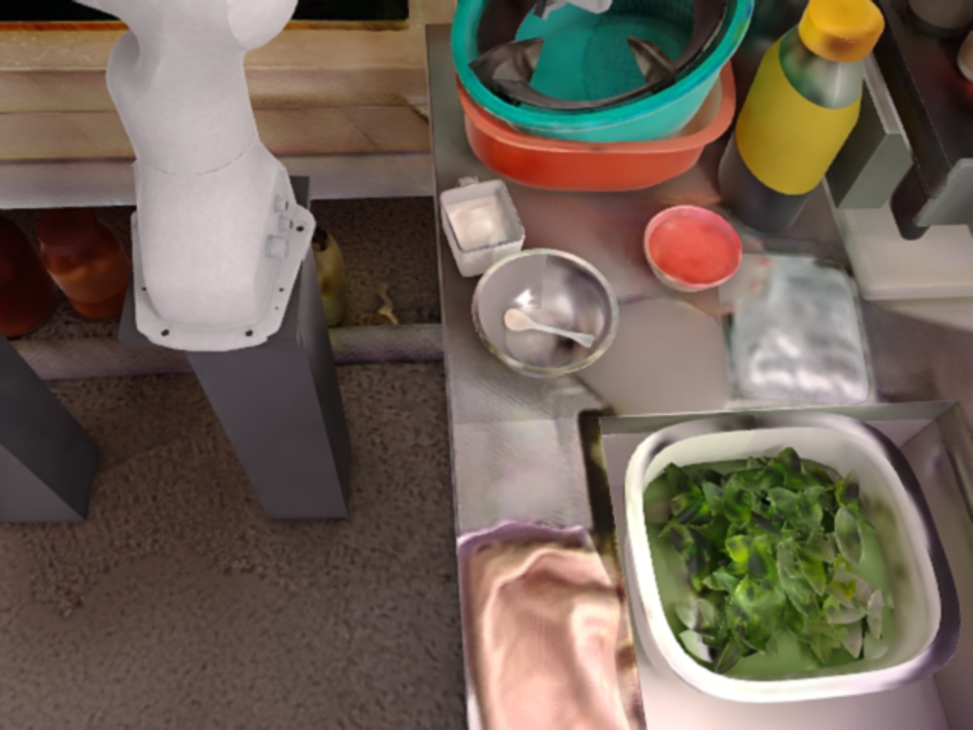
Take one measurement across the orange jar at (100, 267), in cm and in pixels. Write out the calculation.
True size ≈ 12.2 cm
Opposite edges: (60, 288), (127, 255)
Size in pixels = sqrt((127 - 60)^2 + (288 - 255)^2) = 75 px
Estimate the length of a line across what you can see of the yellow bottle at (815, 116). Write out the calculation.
True size ≈ 10.4 cm
Opposite edges: (749, 89), (851, 131)
Size in pixels = sqrt((851 - 749)^2 + (131 - 89)^2) = 110 px
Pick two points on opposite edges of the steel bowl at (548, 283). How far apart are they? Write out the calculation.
True size ≈ 13.0 cm
Opposite edges: (495, 261), (594, 360)
Size in pixels = sqrt((594 - 495)^2 + (360 - 261)^2) = 140 px
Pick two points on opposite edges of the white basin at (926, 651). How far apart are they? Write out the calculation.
True size ≈ 27.9 cm
Opposite edges: (626, 572), (940, 540)
Size in pixels = sqrt((940 - 626)^2 + (572 - 540)^2) = 316 px
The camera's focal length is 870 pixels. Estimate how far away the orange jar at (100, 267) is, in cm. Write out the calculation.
Depth = focal length * true size / size in pixels = 870 * 12.2 / 75 = 141.5 cm
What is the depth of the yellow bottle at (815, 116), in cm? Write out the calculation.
Depth = focal length * true size / size in pixels = 870 * 10.4 / 110 = 82.3 cm
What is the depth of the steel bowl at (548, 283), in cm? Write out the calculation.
Depth = focal length * true size / size in pixels = 870 * 13.0 / 140 = 80.8 cm
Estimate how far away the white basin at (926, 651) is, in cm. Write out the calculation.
Depth = focal length * true size / size in pixels = 870 * 27.9 / 316 = 76.8 cm
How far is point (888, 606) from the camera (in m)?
0.778
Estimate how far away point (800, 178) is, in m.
0.806
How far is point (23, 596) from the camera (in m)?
1.464
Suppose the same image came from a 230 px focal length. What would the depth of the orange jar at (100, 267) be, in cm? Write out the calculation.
Depth = focal length * true size / size in pixels = 230 * 12.2 / 75 = 37.4 cm
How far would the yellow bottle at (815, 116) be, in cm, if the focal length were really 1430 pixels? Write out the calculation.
Depth = focal length * true size / size in pixels = 1430 * 10.4 / 110 = 135.2 cm
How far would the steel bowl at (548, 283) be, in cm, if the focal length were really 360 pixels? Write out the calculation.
Depth = focal length * true size / size in pixels = 360 * 13.0 / 140 = 33.4 cm
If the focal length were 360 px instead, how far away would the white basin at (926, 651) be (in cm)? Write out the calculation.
Depth = focal length * true size / size in pixels = 360 * 27.9 / 316 = 31.8 cm
